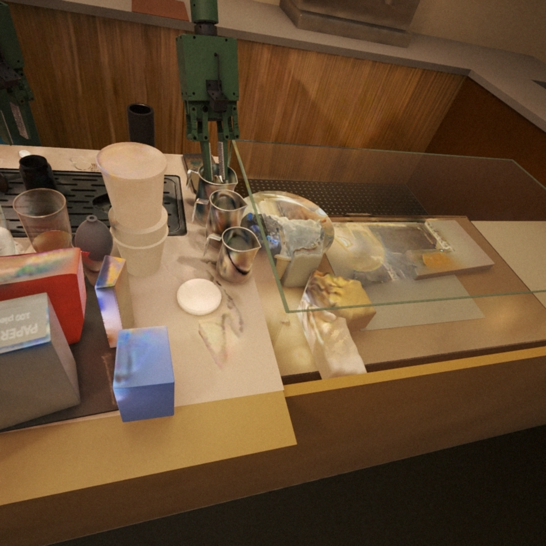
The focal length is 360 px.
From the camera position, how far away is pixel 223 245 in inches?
23.21

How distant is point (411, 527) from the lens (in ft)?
3.853

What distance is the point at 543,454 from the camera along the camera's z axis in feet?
4.743

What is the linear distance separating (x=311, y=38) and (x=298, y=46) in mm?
116

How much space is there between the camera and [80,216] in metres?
0.662

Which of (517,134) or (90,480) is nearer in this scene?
(90,480)

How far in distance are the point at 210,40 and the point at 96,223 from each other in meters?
0.348

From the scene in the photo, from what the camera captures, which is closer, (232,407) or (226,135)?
(232,407)

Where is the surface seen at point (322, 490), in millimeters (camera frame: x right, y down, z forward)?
(164, 725, 1191)

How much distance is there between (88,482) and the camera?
0.400 m

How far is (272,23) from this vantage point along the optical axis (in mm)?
1857

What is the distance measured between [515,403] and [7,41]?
143.0cm

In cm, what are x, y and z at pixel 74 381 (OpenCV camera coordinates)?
(-24.1, 13.2, 43.5)

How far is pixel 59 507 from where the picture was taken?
70.8cm

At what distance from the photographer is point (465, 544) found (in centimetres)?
117.4

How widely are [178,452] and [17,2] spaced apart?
72.59 inches

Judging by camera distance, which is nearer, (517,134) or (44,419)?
(44,419)
